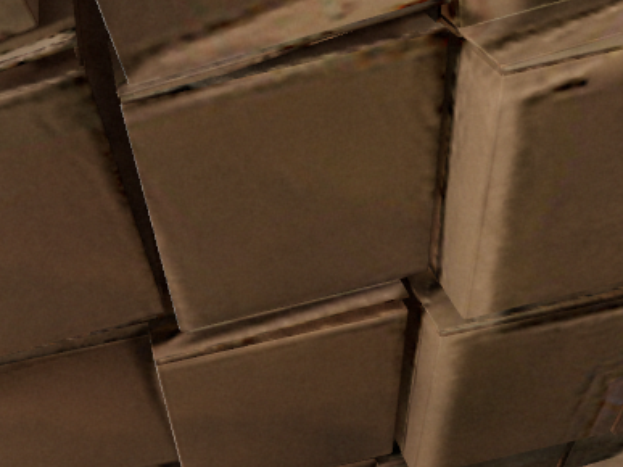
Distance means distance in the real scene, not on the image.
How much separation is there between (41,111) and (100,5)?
0.103ft

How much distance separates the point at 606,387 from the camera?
298 millimetres

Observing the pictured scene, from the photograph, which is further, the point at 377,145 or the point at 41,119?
the point at 377,145

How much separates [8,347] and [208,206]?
3.30 inches

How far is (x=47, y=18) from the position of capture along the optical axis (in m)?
0.172

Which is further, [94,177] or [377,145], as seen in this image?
[377,145]

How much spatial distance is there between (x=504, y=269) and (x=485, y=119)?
0.057 metres

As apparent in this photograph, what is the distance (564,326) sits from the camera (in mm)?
260

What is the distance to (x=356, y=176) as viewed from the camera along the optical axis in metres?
0.210

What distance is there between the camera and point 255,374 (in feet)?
0.803

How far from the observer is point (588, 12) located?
19.0 cm

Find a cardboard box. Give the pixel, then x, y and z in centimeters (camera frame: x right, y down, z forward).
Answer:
(276, 192), at (-1.1, -1.2, 20.4)

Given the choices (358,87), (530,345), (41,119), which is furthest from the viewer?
(530,345)

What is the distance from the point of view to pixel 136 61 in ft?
0.547

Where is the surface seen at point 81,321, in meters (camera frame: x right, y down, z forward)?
(-0.076, 0.029, 0.215)

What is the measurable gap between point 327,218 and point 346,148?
0.026m

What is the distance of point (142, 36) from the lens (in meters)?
0.163

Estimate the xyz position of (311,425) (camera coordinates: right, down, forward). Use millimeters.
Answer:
(-1, 76, 276)
